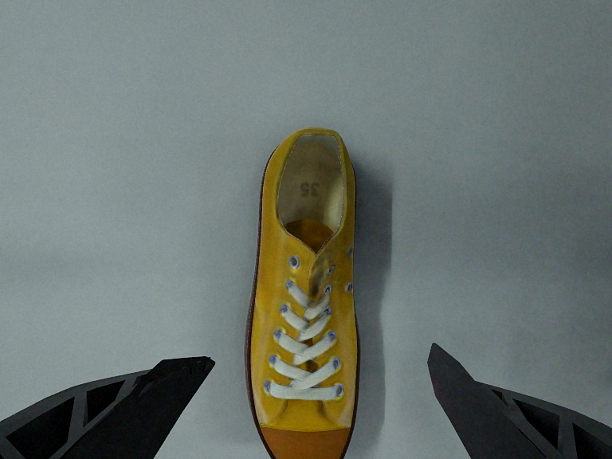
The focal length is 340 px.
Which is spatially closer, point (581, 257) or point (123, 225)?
point (123, 225)

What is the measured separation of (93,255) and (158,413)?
202 millimetres

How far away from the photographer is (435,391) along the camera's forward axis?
114 mm

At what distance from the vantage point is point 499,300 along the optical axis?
272mm

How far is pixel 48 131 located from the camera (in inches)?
9.62

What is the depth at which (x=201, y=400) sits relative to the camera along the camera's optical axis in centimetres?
26.7

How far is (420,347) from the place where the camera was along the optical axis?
0.893 feet

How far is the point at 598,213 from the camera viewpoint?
27.0 centimetres

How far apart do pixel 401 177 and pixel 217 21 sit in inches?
6.81

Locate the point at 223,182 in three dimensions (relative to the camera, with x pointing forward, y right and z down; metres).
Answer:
(0.253, -0.061, -0.035)

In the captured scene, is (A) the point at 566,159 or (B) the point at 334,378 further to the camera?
(A) the point at 566,159

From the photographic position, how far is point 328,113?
9.96 inches

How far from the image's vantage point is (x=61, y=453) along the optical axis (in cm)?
6.1

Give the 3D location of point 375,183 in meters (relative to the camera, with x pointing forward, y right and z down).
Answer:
(0.259, 0.053, -0.035)

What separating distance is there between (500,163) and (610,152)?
8.8 centimetres

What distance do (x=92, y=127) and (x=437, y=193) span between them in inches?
10.13

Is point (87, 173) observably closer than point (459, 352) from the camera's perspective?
Yes
